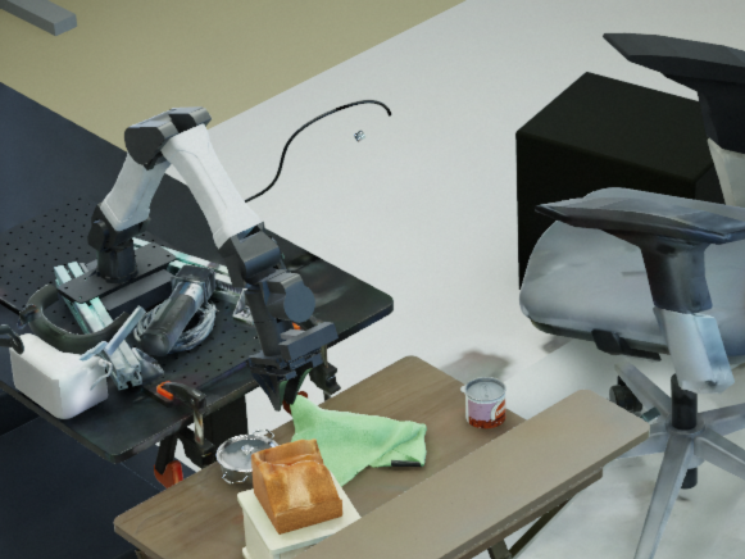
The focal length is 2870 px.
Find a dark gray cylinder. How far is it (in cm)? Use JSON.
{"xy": [182, 299], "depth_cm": 462.4}
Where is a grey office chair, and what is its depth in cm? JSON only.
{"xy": [661, 303], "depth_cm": 491.8}
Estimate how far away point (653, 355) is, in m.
5.164
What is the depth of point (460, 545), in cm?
408.1
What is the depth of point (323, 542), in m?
4.094
